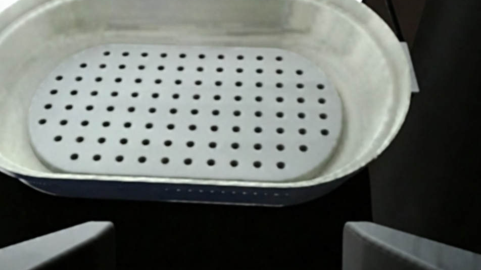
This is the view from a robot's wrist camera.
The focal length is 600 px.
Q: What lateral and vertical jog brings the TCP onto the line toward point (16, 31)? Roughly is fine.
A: In the plane perpendicular to the gripper's axis, the tool must move to align with point (16, 31) by 16 cm left and 3 cm up.
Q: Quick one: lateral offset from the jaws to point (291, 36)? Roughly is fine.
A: The sideways correction needed to align the end effector with point (291, 36) is 6 cm right.
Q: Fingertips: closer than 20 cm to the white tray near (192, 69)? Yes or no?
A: no
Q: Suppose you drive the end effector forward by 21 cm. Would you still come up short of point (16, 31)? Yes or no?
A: yes
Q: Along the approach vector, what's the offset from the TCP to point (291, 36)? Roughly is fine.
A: Counting only the direction the gripper points, point (291, 36) is ahead of the jaw tips by 41 cm.
